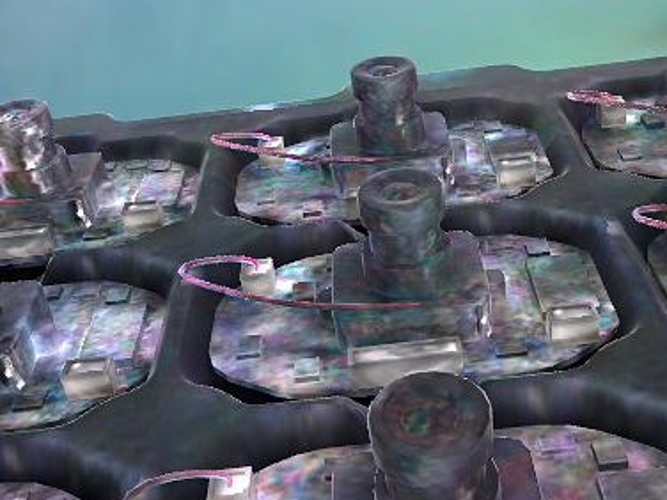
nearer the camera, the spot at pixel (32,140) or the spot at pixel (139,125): The spot at pixel (32,140)
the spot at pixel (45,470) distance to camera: 13.7 centimetres
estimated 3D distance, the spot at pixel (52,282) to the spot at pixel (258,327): 4.8 centimetres
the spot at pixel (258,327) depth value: 15.9 centimetres
